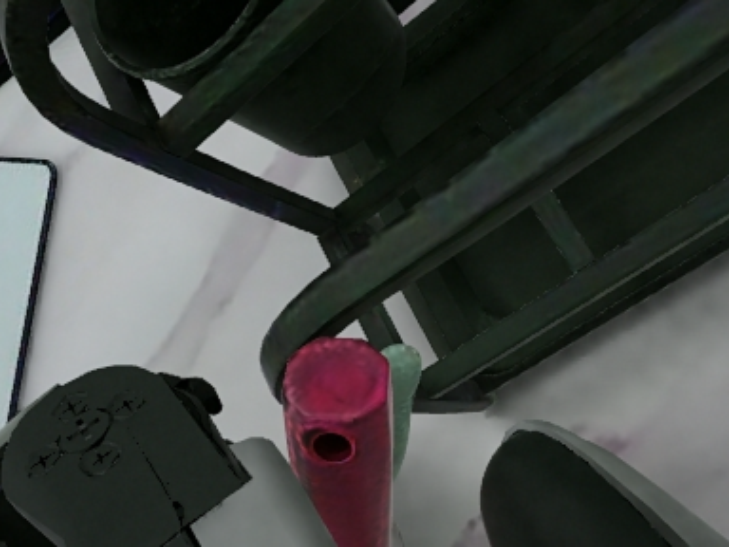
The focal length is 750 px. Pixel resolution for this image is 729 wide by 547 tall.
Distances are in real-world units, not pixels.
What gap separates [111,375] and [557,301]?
0.699 feet

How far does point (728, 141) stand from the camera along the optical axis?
31.2 centimetres

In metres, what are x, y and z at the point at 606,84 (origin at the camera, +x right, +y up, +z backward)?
(0.045, 0.035, -0.140)

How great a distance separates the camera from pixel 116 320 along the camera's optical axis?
475 mm

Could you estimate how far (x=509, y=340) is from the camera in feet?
0.880

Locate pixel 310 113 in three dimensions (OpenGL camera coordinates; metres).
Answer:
(-0.018, 0.054, -0.252)

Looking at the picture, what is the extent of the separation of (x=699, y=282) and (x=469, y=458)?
131mm

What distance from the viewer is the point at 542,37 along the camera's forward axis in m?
0.357

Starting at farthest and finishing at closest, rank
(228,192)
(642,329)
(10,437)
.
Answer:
(642,329) → (228,192) → (10,437)

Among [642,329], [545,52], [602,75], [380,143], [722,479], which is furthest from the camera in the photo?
[380,143]

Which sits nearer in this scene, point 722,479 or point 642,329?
point 722,479

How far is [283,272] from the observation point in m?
0.421

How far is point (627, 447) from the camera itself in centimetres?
32.4

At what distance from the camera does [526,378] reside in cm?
34.9

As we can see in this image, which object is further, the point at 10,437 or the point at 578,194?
the point at 578,194

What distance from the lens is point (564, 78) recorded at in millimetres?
349

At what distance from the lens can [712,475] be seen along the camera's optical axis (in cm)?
30.7

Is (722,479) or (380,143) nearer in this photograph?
(722,479)

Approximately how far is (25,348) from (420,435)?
29.0 cm

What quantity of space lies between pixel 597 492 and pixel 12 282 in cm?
48.8

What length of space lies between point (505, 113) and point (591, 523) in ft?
0.662

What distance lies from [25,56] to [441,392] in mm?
180

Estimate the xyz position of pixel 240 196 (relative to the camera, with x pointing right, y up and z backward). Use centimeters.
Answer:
(-4.3, 2.7, -26.0)
